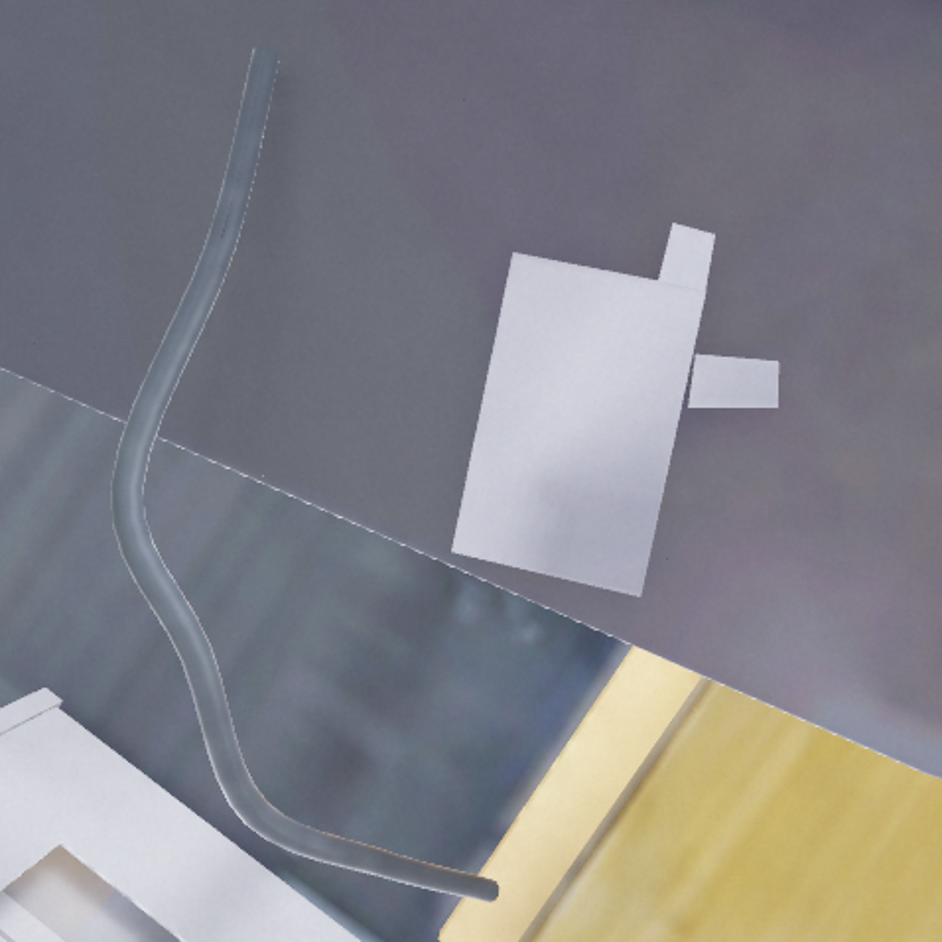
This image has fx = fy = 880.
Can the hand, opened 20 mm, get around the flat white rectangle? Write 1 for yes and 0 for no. 0
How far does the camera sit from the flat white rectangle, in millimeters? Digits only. 159
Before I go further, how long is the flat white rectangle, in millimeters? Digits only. 55
